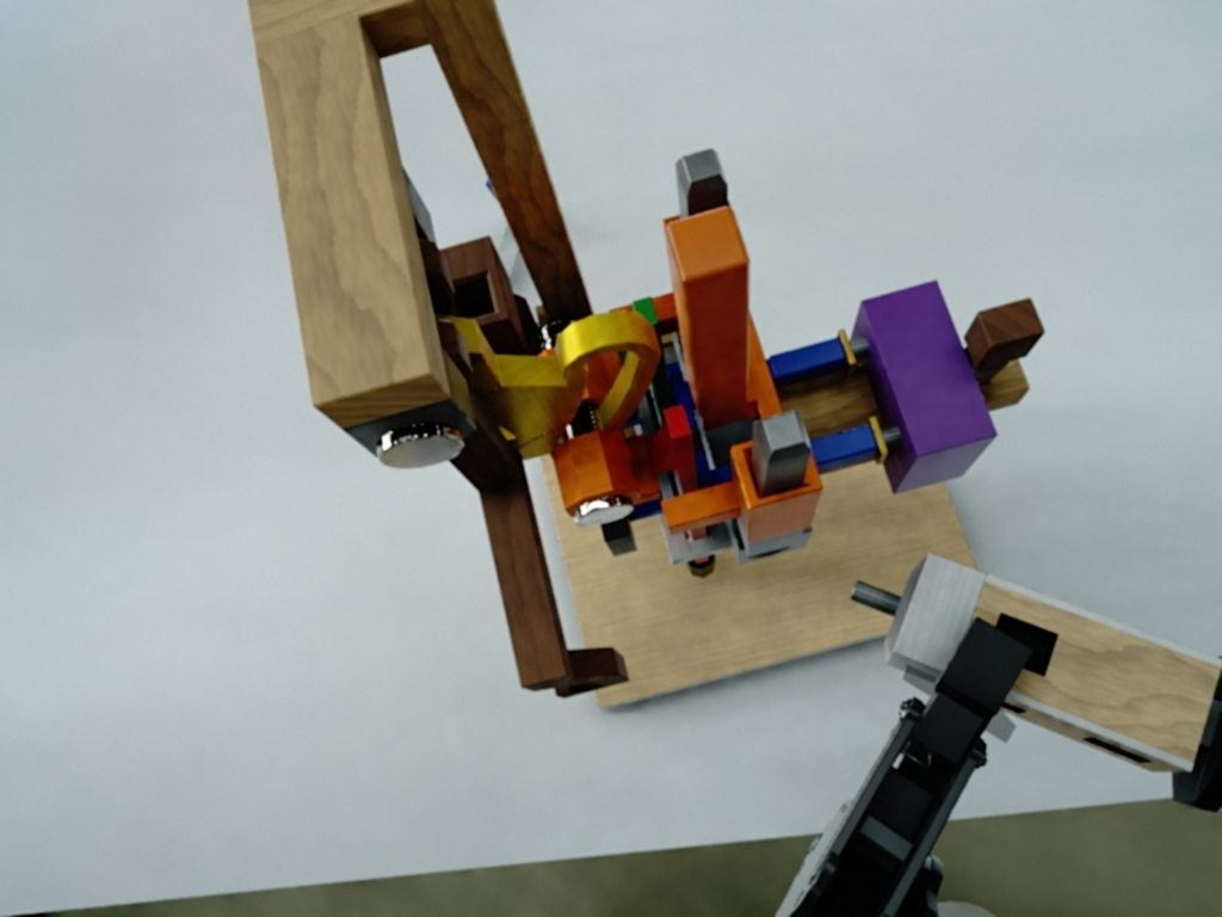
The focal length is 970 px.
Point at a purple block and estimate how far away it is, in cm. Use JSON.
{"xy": [929, 407], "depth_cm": 28.4}
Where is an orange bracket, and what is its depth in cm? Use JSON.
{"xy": [705, 247], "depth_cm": 18.5}
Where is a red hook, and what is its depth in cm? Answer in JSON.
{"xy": [673, 455], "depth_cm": 24.4}
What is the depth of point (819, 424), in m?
0.310
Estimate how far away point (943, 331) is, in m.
0.290
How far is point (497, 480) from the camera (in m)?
0.248
